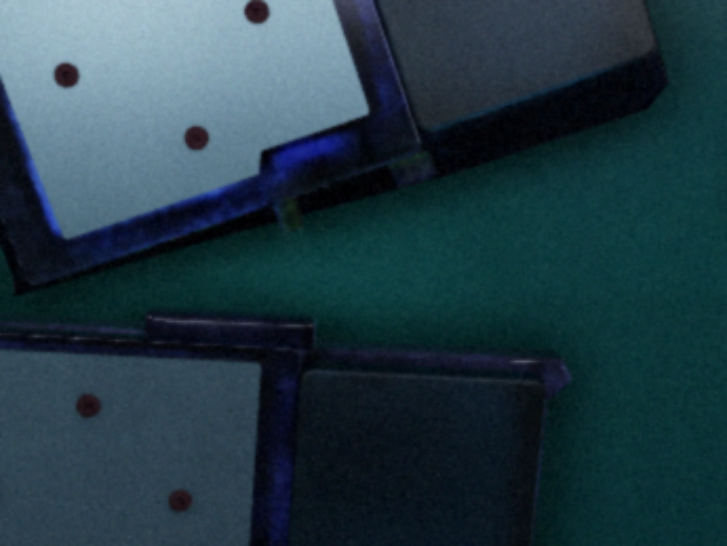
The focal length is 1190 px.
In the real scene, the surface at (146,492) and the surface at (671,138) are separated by 114 mm, point to point.
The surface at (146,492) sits 209 mm from the camera.
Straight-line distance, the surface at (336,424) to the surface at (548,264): 50 mm.
